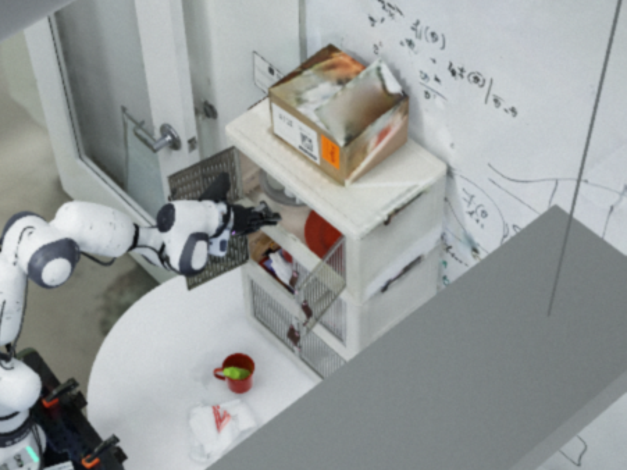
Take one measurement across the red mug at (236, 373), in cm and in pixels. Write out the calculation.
Actual size ≈ 10.4 cm
Opposite edges: (226, 385), (251, 357)
Size in pixels = sqrt((251 - 226)^2 + (385 - 357)^2) = 38 px
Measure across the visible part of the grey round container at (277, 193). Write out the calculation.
Actual size ≈ 13.9 cm
Opposite edges: (258, 177), (300, 211)
Size in pixels = sqrt((300 - 258)^2 + (211 - 177)^2) = 54 px
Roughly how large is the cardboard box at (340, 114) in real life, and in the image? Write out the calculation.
Actual size ≈ 30.1 cm
Opposite edges: (301, 62), (378, 164)
Size in pixels = sqrt((378 - 301)^2 + (164 - 62)^2) = 128 px
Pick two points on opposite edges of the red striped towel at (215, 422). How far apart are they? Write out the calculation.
Actual size ≈ 18.3 cm
Opposite edges: (191, 441), (243, 401)
Size in pixels = sqrt((243 - 191)^2 + (441 - 401)^2) = 66 px
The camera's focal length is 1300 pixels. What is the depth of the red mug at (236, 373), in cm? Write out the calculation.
Depth = focal length * actual size / size in pixels = 1300 * 10.4 / 38 = 355.8 cm
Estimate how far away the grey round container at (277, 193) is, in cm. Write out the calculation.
Depth = focal length * actual size / size in pixels = 1300 * 13.9 / 54 = 334.6 cm
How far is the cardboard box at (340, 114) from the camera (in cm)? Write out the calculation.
Depth = focal length * actual size / size in pixels = 1300 * 30.1 / 128 = 305.7 cm
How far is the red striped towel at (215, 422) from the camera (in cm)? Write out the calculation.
Depth = focal length * actual size / size in pixels = 1300 * 18.3 / 66 = 360.5 cm
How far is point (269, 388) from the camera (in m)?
3.664
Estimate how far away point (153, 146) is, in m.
3.908
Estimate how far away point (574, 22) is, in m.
2.429
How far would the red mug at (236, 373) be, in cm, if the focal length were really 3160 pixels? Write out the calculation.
Depth = focal length * actual size / size in pixels = 3160 * 10.4 / 38 = 864.8 cm
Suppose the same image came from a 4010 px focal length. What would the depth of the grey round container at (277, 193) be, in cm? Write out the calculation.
Depth = focal length * actual size / size in pixels = 4010 * 13.9 / 54 = 1032.2 cm
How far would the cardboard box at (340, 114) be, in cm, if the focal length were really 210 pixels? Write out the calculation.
Depth = focal length * actual size / size in pixels = 210 * 30.1 / 128 = 49.4 cm
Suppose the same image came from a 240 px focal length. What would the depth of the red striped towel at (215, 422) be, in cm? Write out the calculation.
Depth = focal length * actual size / size in pixels = 240 * 18.3 / 66 = 66.5 cm
